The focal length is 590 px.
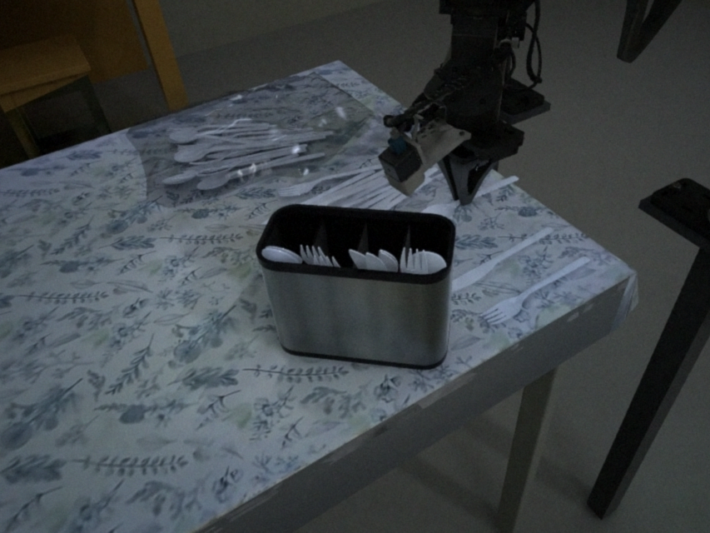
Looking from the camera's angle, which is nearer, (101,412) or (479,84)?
(479,84)

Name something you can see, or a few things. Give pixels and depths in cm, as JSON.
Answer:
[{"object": "clear plastic bag", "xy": [266, 111], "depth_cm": 92.2}, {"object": "stool", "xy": [21, 88], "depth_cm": 183.2}, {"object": "white fork", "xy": [302, 189], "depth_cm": 81.2}]

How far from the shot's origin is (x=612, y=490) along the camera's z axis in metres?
1.086

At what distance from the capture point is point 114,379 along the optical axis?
0.605m

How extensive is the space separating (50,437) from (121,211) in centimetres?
34.4

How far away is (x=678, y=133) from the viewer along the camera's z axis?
214.2 centimetres

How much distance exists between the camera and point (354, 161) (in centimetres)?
85.8

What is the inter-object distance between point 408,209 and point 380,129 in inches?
8.11

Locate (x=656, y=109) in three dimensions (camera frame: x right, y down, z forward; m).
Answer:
(1.192, -0.621, 2.275)

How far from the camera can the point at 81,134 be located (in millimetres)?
2258

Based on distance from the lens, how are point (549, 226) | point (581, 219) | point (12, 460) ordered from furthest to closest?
point (581, 219)
point (549, 226)
point (12, 460)

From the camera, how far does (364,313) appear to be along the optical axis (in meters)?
0.538

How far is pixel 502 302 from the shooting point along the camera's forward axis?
2.075 ft

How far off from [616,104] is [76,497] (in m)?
2.381

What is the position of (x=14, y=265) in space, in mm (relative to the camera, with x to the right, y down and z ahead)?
(-424, -2, 746)

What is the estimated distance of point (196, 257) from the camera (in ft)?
2.395

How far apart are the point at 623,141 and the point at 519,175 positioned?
0.448 m

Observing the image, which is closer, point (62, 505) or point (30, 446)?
point (62, 505)
